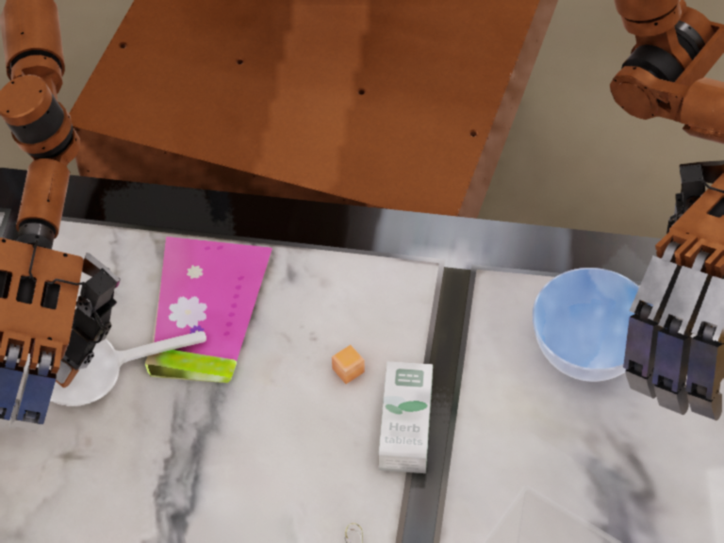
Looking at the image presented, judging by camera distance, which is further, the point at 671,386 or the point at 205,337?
the point at 205,337

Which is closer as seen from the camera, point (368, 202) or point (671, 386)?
point (671, 386)

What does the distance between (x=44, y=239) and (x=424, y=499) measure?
538 mm

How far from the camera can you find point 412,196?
222.6 cm

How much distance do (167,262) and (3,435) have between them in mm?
308

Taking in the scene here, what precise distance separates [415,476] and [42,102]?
622 mm

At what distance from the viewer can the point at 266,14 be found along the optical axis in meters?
2.424

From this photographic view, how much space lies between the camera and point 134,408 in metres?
1.982

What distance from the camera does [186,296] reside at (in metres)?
2.068

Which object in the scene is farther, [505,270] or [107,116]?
[107,116]

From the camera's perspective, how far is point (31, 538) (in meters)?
1.884

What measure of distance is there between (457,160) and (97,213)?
0.501 meters

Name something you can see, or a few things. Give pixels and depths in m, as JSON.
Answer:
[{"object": "flat pink packet", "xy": [225, 286], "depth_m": 2.077}, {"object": "orange block", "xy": [341, 365], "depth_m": 1.980}, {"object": "green white box", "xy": [410, 395], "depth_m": 1.943}]

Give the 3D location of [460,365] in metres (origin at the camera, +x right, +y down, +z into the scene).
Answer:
(0.122, 0.116, 2.011)

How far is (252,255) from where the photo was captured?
6.898 feet

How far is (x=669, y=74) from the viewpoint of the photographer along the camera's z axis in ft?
6.779

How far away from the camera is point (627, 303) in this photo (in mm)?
2007

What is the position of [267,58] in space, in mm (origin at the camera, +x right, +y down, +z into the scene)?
(-138, -310, 2374)
